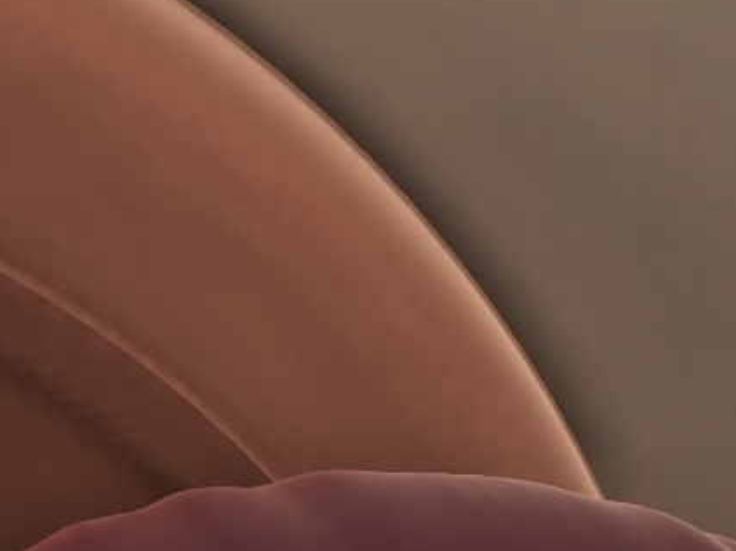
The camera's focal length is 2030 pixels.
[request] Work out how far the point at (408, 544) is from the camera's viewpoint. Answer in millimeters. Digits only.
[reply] 76
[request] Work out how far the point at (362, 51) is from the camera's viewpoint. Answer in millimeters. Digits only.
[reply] 161
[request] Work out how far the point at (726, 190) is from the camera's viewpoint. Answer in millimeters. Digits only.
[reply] 173
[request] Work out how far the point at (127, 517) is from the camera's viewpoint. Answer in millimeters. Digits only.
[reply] 82
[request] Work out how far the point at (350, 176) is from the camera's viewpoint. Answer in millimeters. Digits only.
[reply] 146
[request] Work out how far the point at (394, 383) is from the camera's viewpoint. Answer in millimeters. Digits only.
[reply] 139
